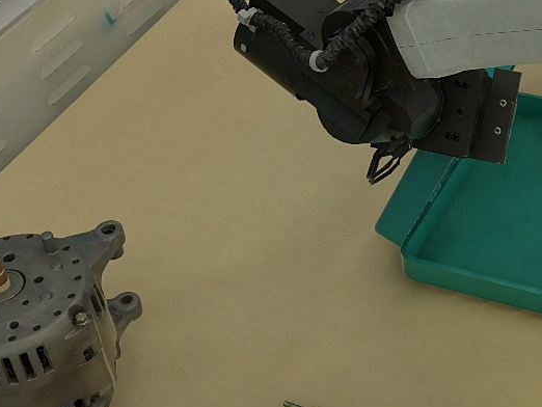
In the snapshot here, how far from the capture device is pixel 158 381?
1.093m

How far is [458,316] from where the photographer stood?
1097 millimetres

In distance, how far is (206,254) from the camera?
1201 mm

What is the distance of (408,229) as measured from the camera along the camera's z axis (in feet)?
3.589

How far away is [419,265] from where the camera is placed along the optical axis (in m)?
1.115

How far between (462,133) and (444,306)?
20.6 cm

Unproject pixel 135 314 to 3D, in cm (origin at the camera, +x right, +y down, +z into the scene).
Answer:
(-10.9, 8.9, 108.0)

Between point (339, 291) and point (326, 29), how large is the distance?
1.190 feet

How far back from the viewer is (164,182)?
50.78 inches

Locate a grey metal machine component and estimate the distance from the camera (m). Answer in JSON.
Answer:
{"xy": [57, 280], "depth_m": 0.992}

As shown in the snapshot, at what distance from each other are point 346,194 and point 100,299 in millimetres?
310

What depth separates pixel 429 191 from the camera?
1053mm

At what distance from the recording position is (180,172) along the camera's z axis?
4.256 feet

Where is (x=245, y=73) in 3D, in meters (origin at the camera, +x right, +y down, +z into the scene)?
(-0.027, -0.137, 1.410)
